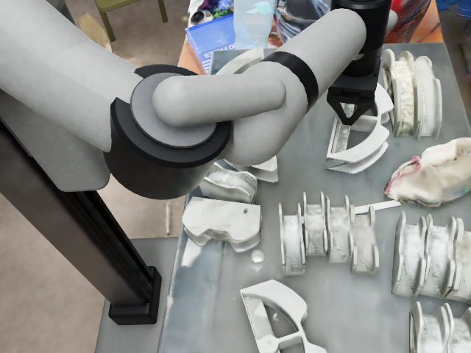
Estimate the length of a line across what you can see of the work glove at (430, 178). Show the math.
Real span ≈ 8.3 cm
Opposite edges: (422, 153), (440, 204)
Apparent span = √((440 − 422)² + (204 − 153)²) = 54 px
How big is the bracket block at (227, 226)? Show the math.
Real span ≈ 11.8 cm
Opposite edges: (181, 220), (261, 231)
Apparent span = √((261 − 181)² + (231 − 220)²) = 81 px
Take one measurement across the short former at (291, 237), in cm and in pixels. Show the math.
Real span ≈ 8.2 cm
Opposite edges: (290, 215), (294, 274)
Apparent span = √((294 − 290)² + (274 − 215)²) = 59 px
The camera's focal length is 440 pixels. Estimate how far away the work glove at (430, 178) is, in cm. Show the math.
Distance = focal length × real span / apparent span = 440 × 8.3 / 54 = 67.6 cm
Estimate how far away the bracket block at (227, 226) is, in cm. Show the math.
Distance = focal length × real span / apparent span = 440 × 11.8 / 81 = 64.1 cm
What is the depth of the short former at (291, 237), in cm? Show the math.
Distance = focal length × real span / apparent span = 440 × 8.2 / 59 = 61.2 cm
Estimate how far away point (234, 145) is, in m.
0.343
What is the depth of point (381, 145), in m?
0.709
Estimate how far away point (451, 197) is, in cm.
62.8
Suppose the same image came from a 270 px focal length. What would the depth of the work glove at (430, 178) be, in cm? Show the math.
Distance = focal length × real span / apparent span = 270 × 8.3 / 54 = 41.5 cm
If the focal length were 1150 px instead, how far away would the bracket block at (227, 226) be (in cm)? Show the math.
Distance = focal length × real span / apparent span = 1150 × 11.8 / 81 = 167.5 cm
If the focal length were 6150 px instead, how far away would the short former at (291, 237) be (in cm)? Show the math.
Distance = focal length × real span / apparent span = 6150 × 8.2 / 59 = 854.7 cm
